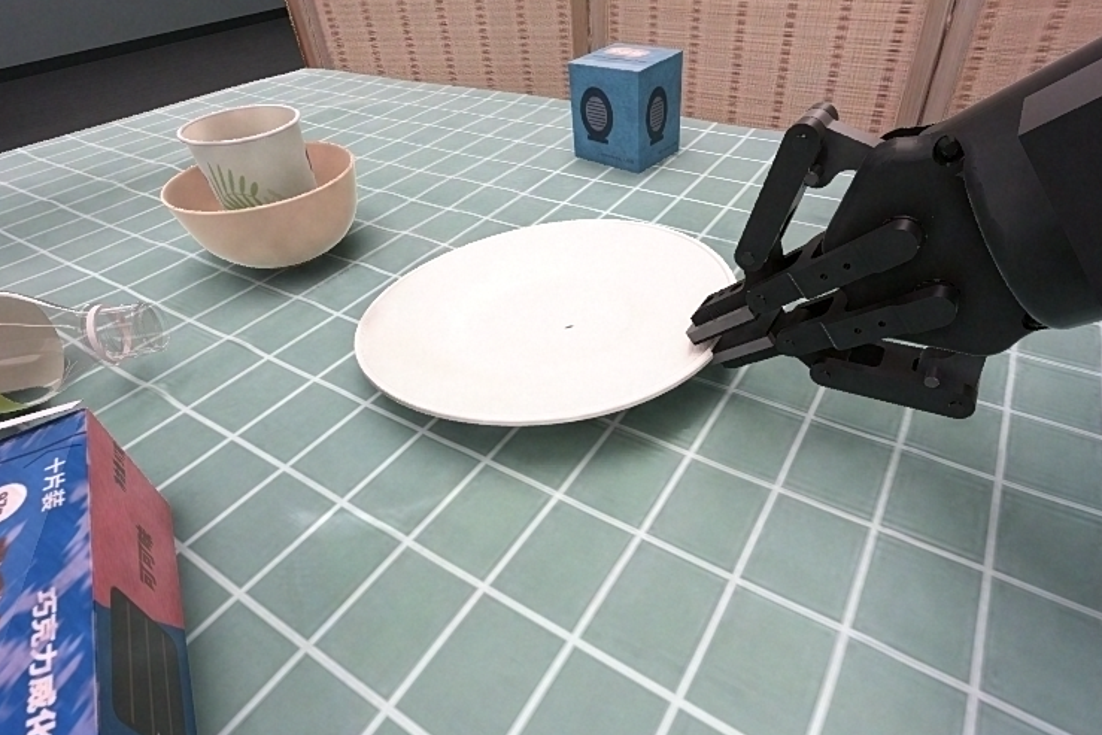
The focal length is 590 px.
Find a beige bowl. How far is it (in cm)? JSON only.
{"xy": [290, 236], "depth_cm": 36.5}
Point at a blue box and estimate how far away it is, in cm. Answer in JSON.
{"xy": [613, 133], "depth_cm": 49.1}
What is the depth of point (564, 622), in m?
0.20
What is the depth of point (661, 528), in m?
0.23
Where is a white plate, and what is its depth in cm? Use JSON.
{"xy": [500, 325], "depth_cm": 33.4}
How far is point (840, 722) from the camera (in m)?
0.18
